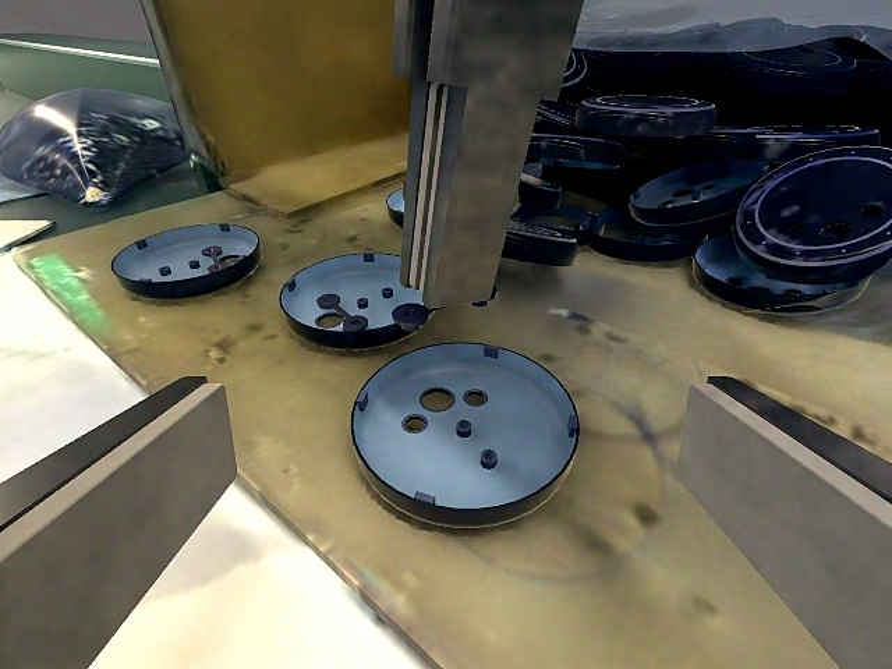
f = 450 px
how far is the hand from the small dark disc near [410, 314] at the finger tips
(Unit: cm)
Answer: 5.0
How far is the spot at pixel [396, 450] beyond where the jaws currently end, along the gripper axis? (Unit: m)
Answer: 0.048
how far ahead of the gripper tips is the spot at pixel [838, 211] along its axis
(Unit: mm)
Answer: 113
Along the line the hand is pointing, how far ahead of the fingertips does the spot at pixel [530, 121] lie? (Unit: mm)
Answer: 37
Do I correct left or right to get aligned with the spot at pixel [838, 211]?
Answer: right
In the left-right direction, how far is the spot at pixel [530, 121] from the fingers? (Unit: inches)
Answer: 0.6 to the right
